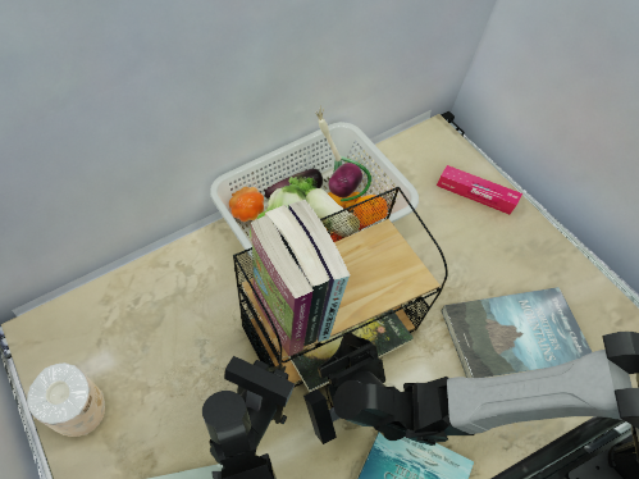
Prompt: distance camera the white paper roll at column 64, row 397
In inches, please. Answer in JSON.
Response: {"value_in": 30.2}

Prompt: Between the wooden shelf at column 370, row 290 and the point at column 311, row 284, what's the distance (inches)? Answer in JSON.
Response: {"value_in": 9.8}

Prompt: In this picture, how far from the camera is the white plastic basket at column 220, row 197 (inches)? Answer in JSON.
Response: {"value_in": 41.0}

